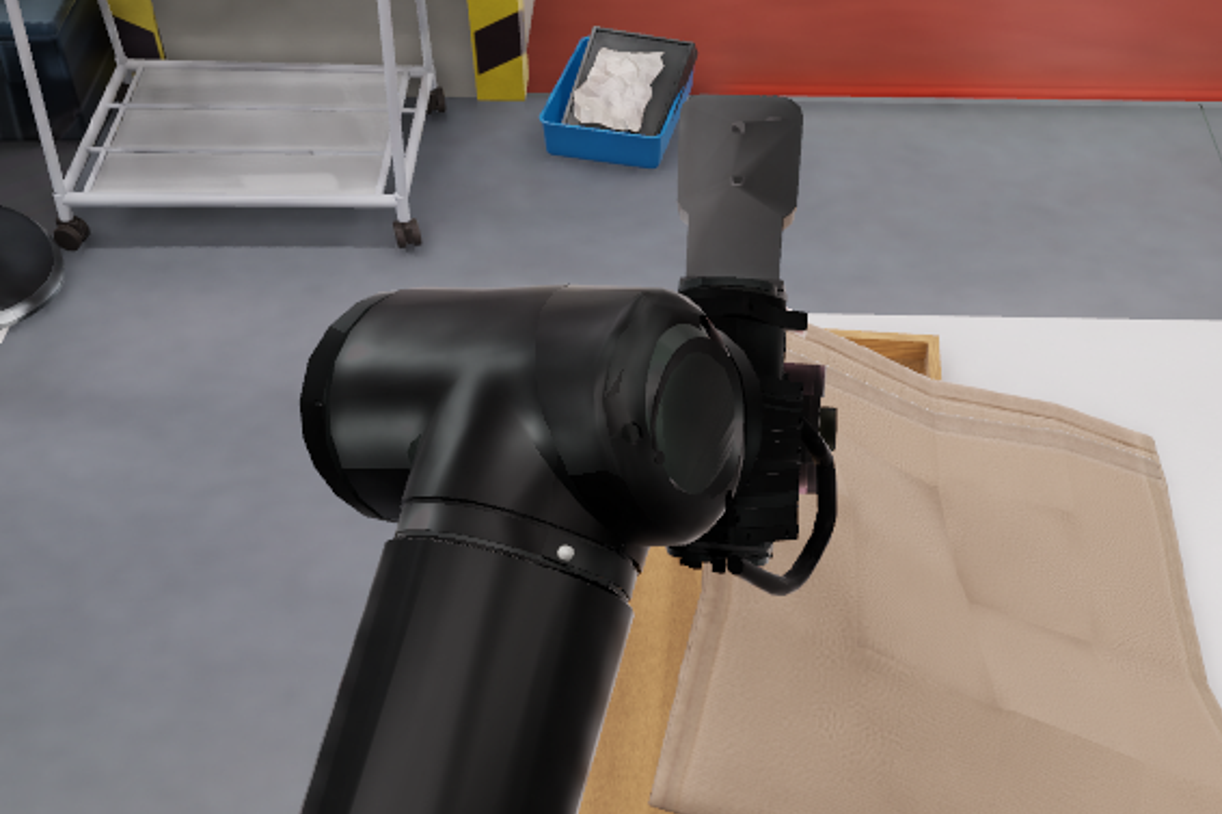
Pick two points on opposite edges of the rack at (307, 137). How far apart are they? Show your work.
Actual size ≈ 67.0 cm
Edges: (26, 80), (435, 77)
Size in the image = √((435 - 26)² + (80 - 77)²) = 409 px
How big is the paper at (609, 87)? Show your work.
Actual size ≈ 11.8 cm
Edges: (583, 85), (651, 92)
Size in the image = √((651 - 583)² + (92 - 85)²) = 68 px
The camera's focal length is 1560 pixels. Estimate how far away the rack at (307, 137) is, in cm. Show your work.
Distance = focal length · actual size / size in the image = 1560 · 67.0 / 409 = 255.6 cm
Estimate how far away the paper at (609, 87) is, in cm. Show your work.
Distance = focal length · actual size / size in the image = 1560 · 11.8 / 68 = 270.7 cm
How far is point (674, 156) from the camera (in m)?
2.667
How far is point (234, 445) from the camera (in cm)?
215.7
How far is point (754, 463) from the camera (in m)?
0.525
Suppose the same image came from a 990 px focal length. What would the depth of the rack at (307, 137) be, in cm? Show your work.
Distance = focal length · actual size / size in the image = 990 · 67.0 / 409 = 162.2 cm
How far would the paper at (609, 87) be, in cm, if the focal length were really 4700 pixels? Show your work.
Distance = focal length · actual size / size in the image = 4700 · 11.8 / 68 = 815.6 cm
